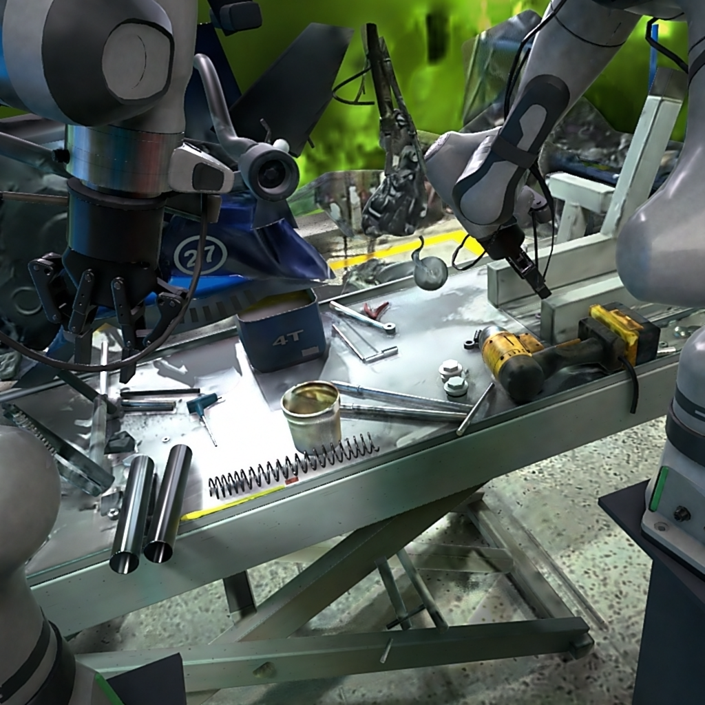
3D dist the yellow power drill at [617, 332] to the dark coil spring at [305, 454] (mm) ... 554
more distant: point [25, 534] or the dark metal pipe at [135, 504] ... dark metal pipe at [135, 504]
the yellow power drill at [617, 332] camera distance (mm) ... 1059
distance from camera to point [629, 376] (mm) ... 1049
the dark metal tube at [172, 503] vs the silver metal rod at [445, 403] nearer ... dark metal tube
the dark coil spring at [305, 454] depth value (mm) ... 943
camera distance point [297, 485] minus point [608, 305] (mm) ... -201
